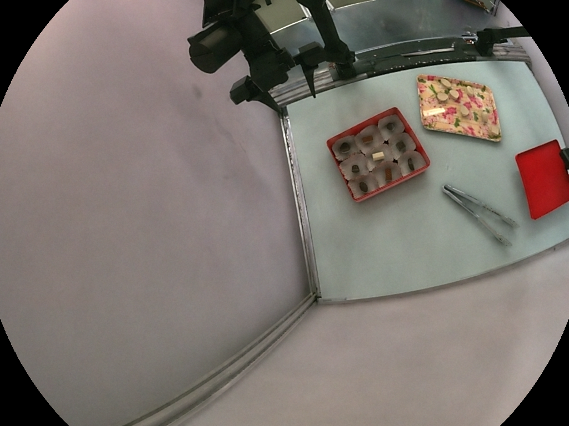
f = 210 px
Operator: Looking from the camera, how much further away is the red box at pixel (384,114) than pixel (136,184)? Give it in metres. A rough figure will do. Format: JSON
Robot: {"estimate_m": 0.29}
Operator: Of the tray at pixel (449,120) and pixel (246,26), which is a longer way from the camera? Format: JSON
Robot: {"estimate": "tray at pixel (449,120)"}
Operator: Tell me the distance from the viewpoint to the white paper cup at pixel (338,156). Give it in metres. A rough figure will do. Format: JSON
Robot: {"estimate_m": 0.62}
Operator: what depth is pixel (363,377) at
Give it in metres. A rough figure will do. Format: JSON
Robot: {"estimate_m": 0.24}
